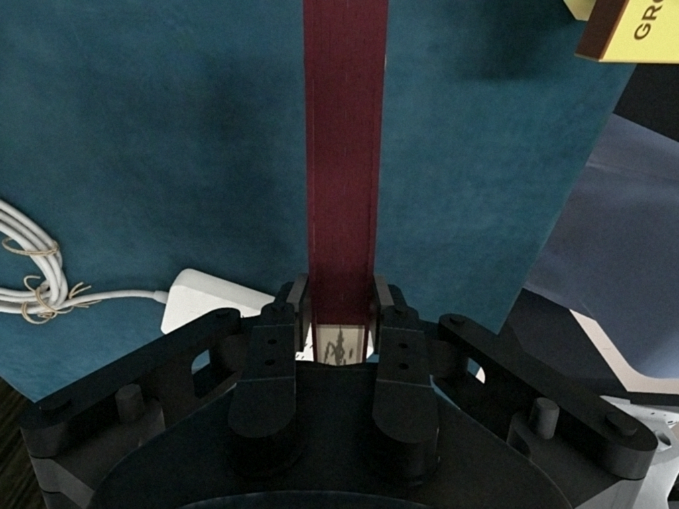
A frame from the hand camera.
the coiled power cord near (x=52, y=269) depth value (cm): 31.9
which farther point (x=73, y=90) vs point (x=351, y=296): point (x=73, y=90)
point (x=31, y=373) camera depth (cm): 47.7
point (x=351, y=296) → the coiled power cord near (x=52, y=269) length (cm): 33.7
farther target (point (x=603, y=14), point (x=383, y=62)): point (x=603, y=14)
distance from camera to point (x=315, y=32) (cm): 8.9
point (x=307, y=323) distance from lens (cm): 13.9
